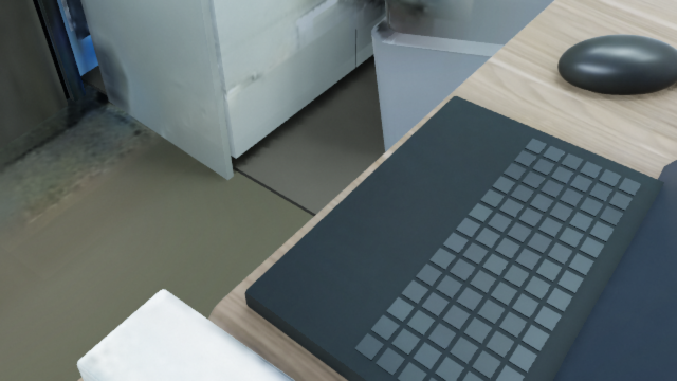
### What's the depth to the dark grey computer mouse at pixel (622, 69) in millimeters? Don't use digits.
Seven hundred forty-four millimetres.

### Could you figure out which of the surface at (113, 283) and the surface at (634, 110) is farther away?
The surface at (113, 283).

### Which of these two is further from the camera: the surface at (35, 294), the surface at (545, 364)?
The surface at (35, 294).

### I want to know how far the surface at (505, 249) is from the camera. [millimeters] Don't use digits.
Six hundred three millimetres.

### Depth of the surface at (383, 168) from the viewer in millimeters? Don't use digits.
Six hundred sixty-seven millimetres.

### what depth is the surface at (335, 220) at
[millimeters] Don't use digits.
Six hundred twenty-six millimetres.

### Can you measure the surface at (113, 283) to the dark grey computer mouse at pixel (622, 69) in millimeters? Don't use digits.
One thousand two hundred twelve millimetres.

